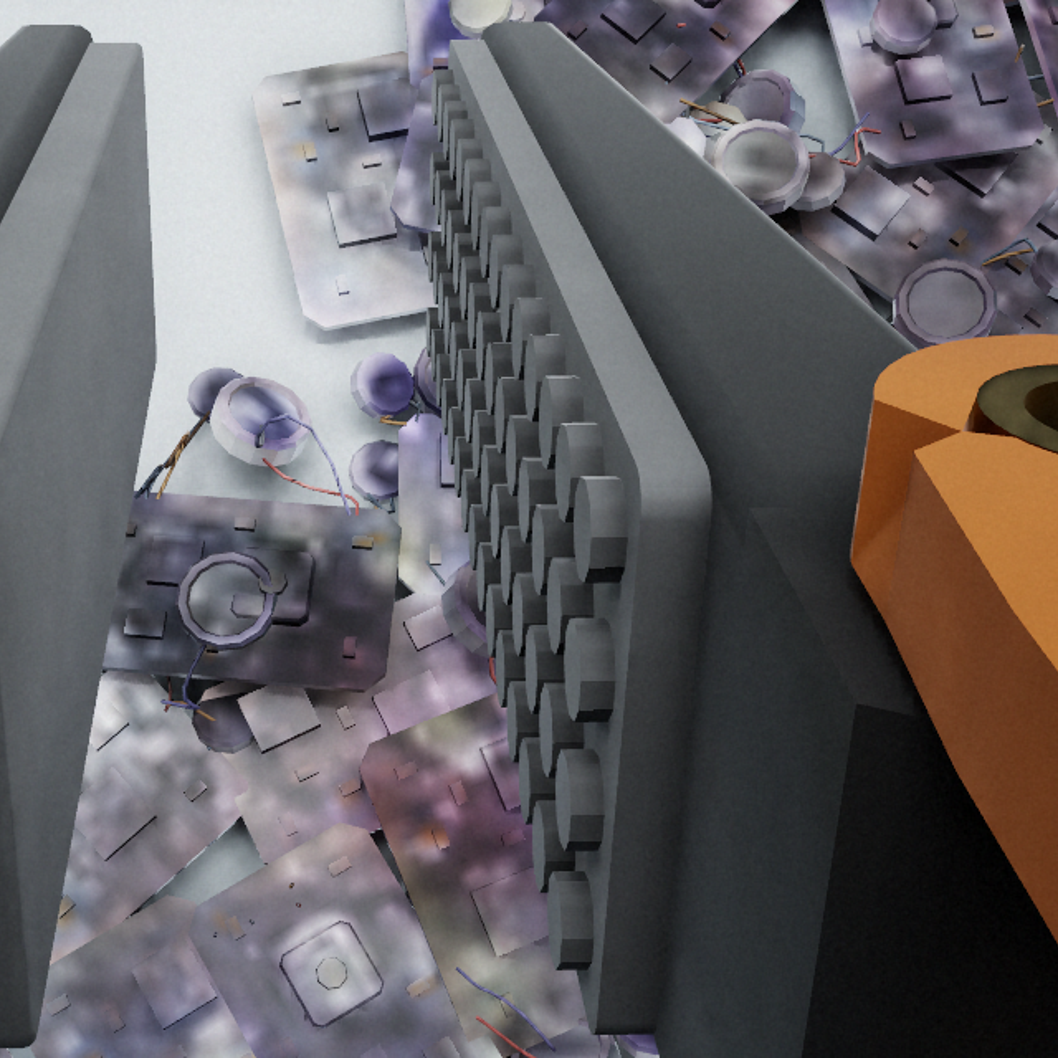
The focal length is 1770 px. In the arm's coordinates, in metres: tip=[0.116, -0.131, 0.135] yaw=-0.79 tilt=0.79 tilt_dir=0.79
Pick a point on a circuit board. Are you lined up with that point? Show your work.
Circuit board: pixel (319, 556)
Spot straight below the gripper: (295, 442)
Offset right in the image ≈ 0.001 m
Offset up in the image ≈ -0.008 m
Image right, in the arm's axes = (cos(yaw), sin(yaw)) = (cos(-0.79), sin(-0.79)) = (0.704, -0.710)
Image up, in the arm's axes = (-sin(yaw), cos(yaw)) = (0.710, 0.704)
Move = offset right * image right + offset up * image up = 0.001 * (0.704, -0.710) + (-0.008) * (0.710, 0.704) = (-0.005, -0.006) m
Target = tip + move = (0.116, -0.131) + (-0.005, -0.006) = (0.111, -0.137) m
Length of the move = sqrt((-0.005)^2 + (-0.006)^2) = 0.008 m
Lined up (within 0.02 m)? 0.008 < 0.02, so yes
